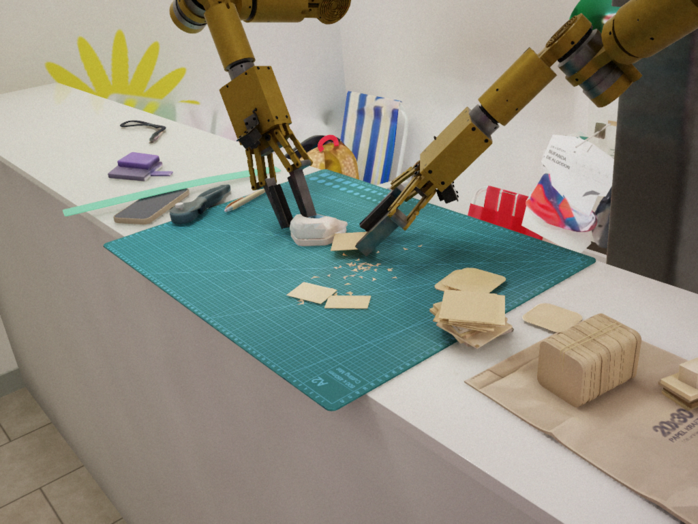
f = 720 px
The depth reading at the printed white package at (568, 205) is 192.6 cm.
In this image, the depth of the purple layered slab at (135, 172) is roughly 145.6 cm.
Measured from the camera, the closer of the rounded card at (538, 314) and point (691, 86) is the rounded card at (538, 314).
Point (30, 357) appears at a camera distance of 238.6 cm.
